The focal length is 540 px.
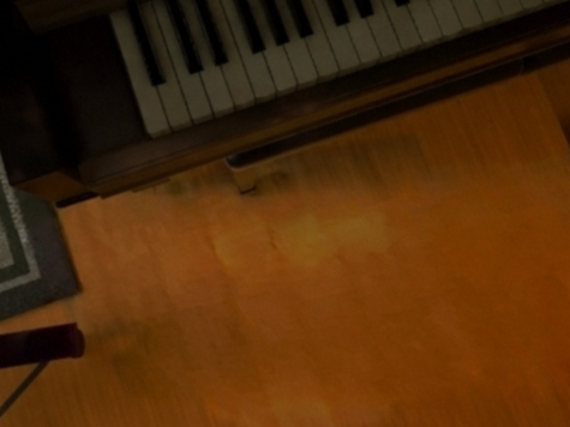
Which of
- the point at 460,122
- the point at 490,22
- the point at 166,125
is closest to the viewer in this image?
the point at 166,125

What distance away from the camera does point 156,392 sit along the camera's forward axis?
4.061ft

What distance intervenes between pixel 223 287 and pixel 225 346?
0.13m

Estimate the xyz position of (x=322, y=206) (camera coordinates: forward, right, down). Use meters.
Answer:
(1.307, 0.089, -0.016)

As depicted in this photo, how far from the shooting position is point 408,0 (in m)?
0.58

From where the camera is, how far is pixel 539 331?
1.31m

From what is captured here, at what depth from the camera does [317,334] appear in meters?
1.27

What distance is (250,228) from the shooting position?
1290 mm

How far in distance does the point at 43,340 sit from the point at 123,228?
303mm

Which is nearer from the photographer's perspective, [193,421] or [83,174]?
[83,174]

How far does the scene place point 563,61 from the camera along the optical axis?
902 millimetres

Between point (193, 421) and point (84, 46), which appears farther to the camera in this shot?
point (193, 421)

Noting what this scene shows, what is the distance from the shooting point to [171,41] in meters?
0.56

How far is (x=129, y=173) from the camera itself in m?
0.57

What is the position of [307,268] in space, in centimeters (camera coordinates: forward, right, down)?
(128.9, 5.3, 12.9)

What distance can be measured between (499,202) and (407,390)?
1.646ft

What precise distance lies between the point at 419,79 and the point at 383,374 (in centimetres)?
85.0

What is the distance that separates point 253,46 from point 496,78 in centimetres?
48.5

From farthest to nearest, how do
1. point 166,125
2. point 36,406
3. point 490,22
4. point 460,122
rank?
point 460,122, point 36,406, point 490,22, point 166,125

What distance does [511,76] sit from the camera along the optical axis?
0.88 meters

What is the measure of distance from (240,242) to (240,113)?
733 millimetres

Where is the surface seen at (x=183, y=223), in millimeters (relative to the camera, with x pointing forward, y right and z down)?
(1280, -243, 24)

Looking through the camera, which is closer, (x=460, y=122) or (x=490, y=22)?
(x=490, y=22)
